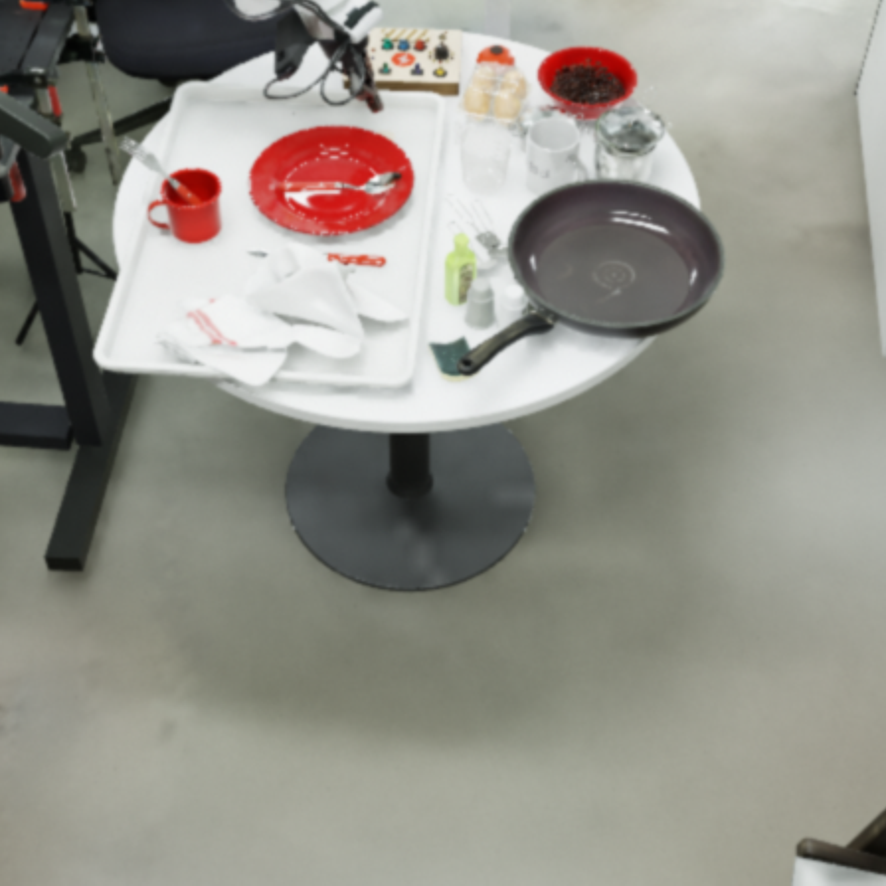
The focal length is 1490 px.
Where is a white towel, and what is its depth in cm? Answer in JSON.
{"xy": [293, 265], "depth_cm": 210.7}
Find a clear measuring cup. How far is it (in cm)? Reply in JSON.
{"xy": [473, 143], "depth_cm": 233.4}
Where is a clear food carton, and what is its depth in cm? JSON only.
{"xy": [503, 88], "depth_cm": 239.8}
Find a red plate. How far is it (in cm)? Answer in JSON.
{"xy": [349, 147], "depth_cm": 238.7}
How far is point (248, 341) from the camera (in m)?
2.063
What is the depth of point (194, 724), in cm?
255.1
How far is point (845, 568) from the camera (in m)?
2.750
